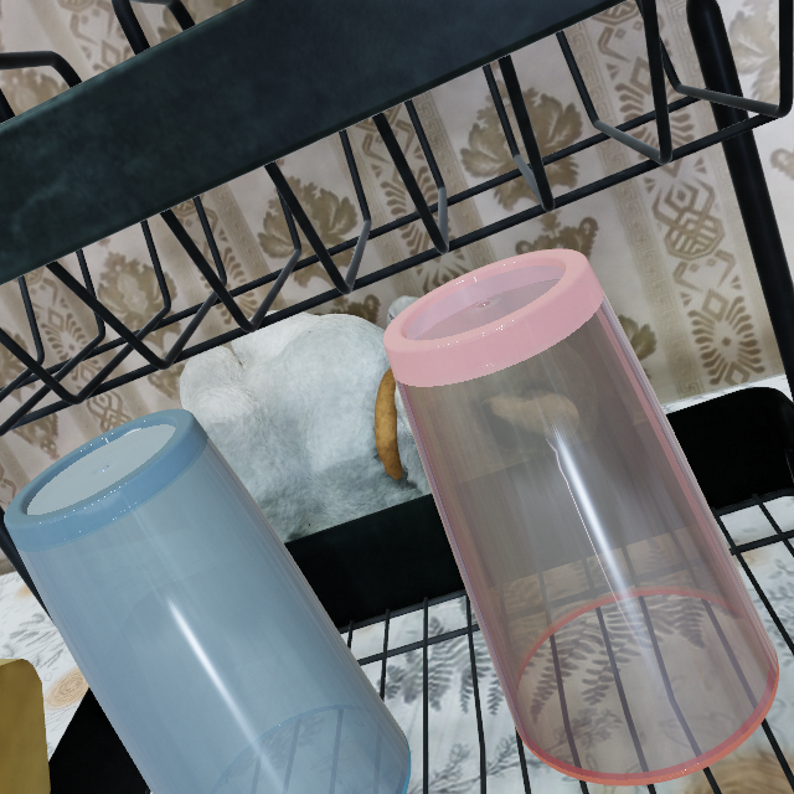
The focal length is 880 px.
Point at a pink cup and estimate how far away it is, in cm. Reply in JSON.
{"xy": [561, 417], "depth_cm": 22.1}
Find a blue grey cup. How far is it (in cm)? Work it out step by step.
Location: (189, 699)
Edges: (101, 709), (306, 579)
Span in pixels = √((306 - 101)² + (709 - 579)²) = 243 px
True span ≈ 7.1 cm
Distance from the camera = focal length · true span / span in pixels = 880 · 7.1 / 243 = 25.7 cm
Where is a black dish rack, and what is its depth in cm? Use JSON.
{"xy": [346, 62], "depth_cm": 10.3}
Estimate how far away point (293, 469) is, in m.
0.477
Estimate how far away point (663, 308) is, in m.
0.515
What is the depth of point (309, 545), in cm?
37.9
